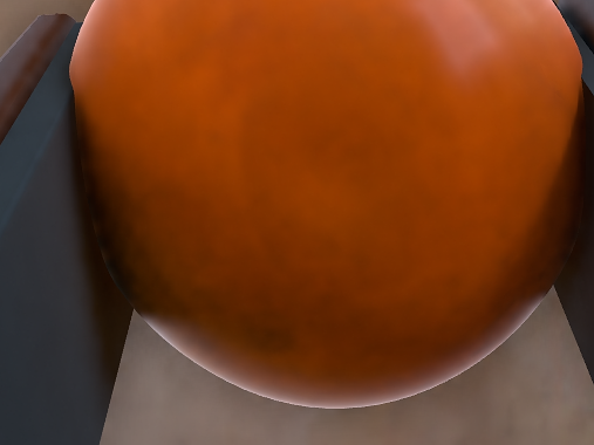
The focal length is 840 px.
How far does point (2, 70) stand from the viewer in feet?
0.211

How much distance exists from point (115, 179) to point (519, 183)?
2.8 cm

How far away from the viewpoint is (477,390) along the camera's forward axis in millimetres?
111

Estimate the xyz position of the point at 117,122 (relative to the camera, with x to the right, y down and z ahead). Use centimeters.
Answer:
(-1.2, -0.7, 5.7)

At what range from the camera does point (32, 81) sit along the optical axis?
64 millimetres

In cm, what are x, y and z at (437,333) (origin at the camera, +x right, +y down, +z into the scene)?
(1.0, 0.8, 5.7)

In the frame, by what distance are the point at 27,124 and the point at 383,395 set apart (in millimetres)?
32

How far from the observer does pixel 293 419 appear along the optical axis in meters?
0.113

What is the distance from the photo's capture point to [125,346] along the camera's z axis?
11.3cm

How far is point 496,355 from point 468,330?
0.183ft

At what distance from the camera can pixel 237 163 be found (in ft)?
0.175

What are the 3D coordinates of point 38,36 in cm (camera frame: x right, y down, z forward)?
(-2.1, -1.5, 7.0)

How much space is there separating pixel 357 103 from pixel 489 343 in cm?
2.1

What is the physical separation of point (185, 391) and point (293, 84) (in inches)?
2.77

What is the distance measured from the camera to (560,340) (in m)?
0.110

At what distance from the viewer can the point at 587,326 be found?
0.203ft

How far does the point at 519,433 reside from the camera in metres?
0.111
